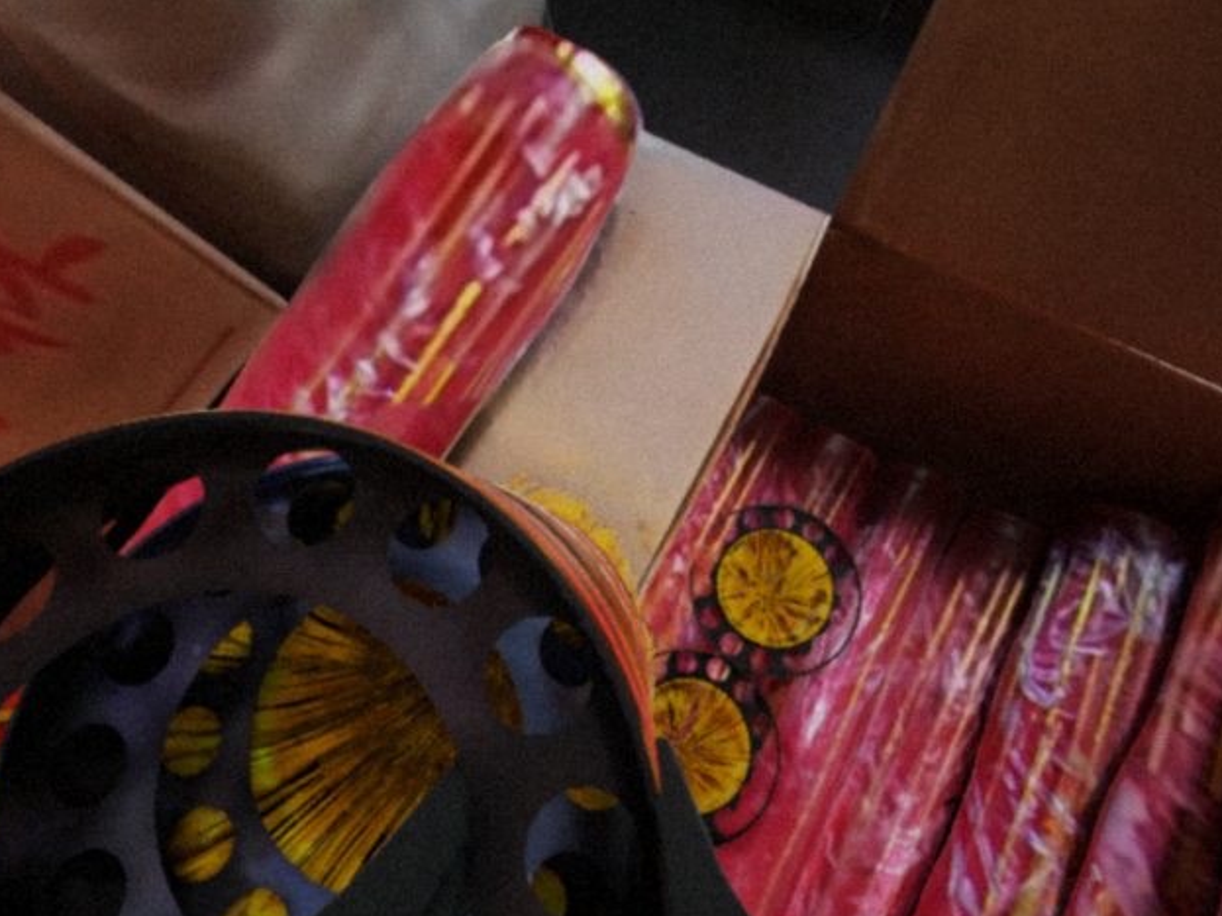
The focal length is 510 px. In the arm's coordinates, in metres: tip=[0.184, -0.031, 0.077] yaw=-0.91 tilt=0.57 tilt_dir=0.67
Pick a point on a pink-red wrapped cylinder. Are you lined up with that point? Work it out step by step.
Pink-red wrapped cylinder: pixel (487, 206)
Spot straight below the gripper: (587, 711)
Error right in the image ~ -0.066 m
Error up in the image ~ 0.218 m
Image right, in the arm's axes = (cos(yaw), sin(yaw)) = (cos(-0.91), sin(-0.91)) = (0.614, -0.790)
Image up, in the arm's axes = (-sin(yaw), cos(yaw)) = (0.790, 0.614)
Move = error right * image right + error up * image up = -0.066 * (0.614, -0.790) + 0.218 * (0.790, 0.614) = (0.132, 0.186) m
Target = tip + move = (0.184, -0.031) + (0.132, 0.186) = (0.316, 0.155) m
Length of the move = sqrt(0.132**2 + 0.186**2) = 0.228 m
Lined up (within 0.02 m)? 0.228 >= 0.02, so no
